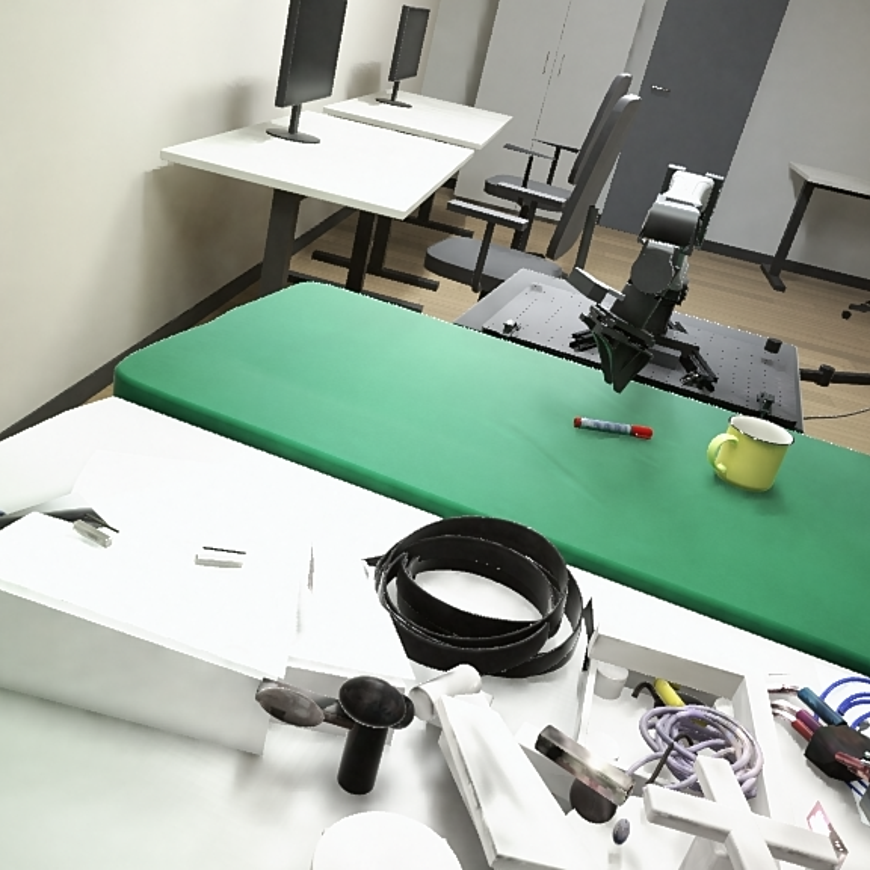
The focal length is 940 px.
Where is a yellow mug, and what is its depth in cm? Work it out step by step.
Location: (748, 456)
Edge pixels: (717, 436), (779, 467)
Span in the image = sqrt((779 - 717)^2 + (467 - 436)^2) = 69 px
Real span: about 10.3 cm
Depth = focal length * real span / span in the image = 940 * 10.3 / 69 = 140.3 cm
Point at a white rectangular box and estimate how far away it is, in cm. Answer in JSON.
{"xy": [91, 592], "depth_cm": 78.7}
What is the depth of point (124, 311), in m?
2.950
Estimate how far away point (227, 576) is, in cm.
92.9
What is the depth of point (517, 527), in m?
1.007
